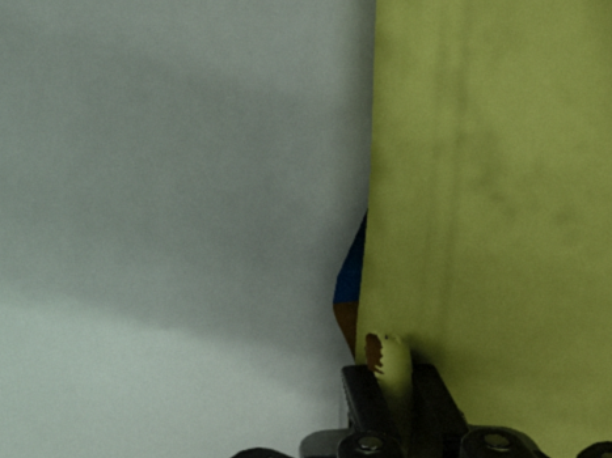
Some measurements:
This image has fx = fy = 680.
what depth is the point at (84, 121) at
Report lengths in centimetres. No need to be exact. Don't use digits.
sixteen centimetres

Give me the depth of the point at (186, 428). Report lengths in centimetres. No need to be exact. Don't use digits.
eighteen centimetres

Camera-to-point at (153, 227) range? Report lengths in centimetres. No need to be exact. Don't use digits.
seventeen centimetres

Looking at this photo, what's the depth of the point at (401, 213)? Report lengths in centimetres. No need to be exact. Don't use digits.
sixteen centimetres

